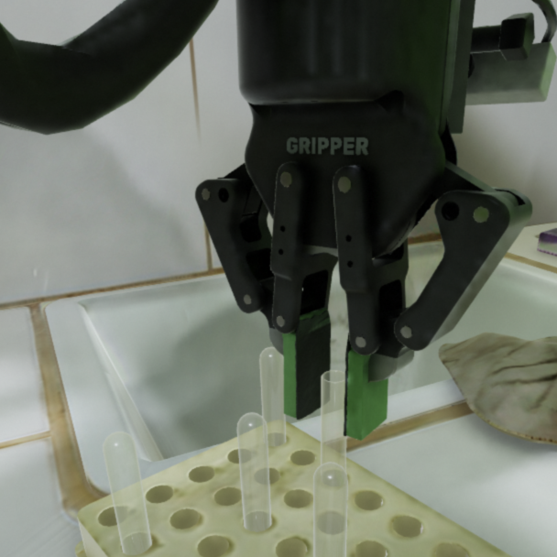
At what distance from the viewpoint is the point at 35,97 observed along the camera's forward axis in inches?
5.42

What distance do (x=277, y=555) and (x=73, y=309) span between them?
1.273 ft

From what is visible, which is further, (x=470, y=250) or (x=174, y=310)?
(x=174, y=310)

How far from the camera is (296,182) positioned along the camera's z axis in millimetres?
208

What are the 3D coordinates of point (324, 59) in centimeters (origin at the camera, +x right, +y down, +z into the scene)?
(1.4, -6.3, 17.3)

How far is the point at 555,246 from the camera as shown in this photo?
657mm

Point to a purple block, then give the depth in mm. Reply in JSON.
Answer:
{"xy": [551, 243], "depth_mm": 662}

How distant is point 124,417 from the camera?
345mm

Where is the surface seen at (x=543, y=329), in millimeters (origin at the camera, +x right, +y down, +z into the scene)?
(274, 53, 567)

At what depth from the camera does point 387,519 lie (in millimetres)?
217

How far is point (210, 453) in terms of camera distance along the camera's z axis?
0.872ft

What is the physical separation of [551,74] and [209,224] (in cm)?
16.5

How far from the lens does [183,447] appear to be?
2.074 ft

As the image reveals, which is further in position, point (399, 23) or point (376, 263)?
point (376, 263)

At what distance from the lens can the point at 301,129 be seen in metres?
0.210

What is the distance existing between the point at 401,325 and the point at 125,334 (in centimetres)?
43.2

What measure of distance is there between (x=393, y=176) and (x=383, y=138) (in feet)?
0.041

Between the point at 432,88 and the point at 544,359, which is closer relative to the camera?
the point at 432,88
